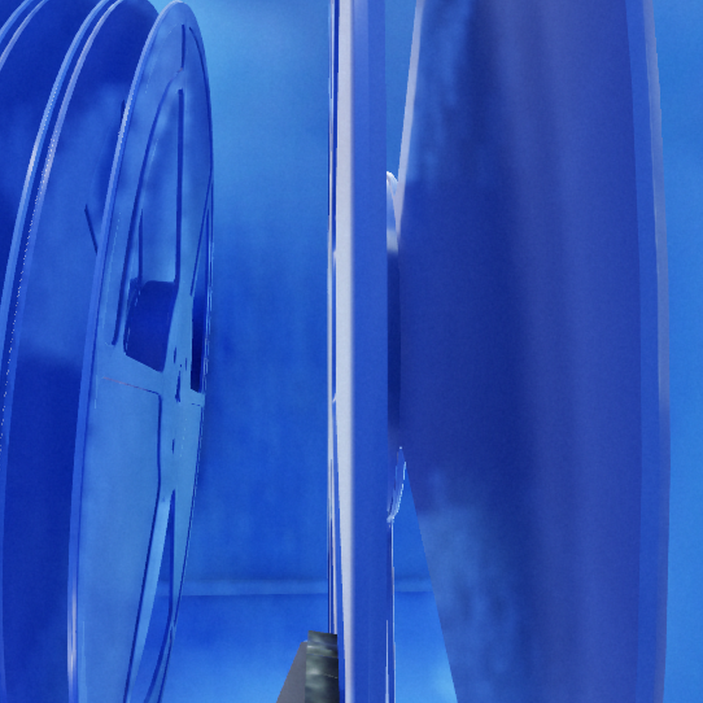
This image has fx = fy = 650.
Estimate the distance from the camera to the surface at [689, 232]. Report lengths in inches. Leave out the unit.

14.5

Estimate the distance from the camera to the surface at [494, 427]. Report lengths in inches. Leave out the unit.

2.7

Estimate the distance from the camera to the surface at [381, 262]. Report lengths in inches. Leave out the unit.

1.4

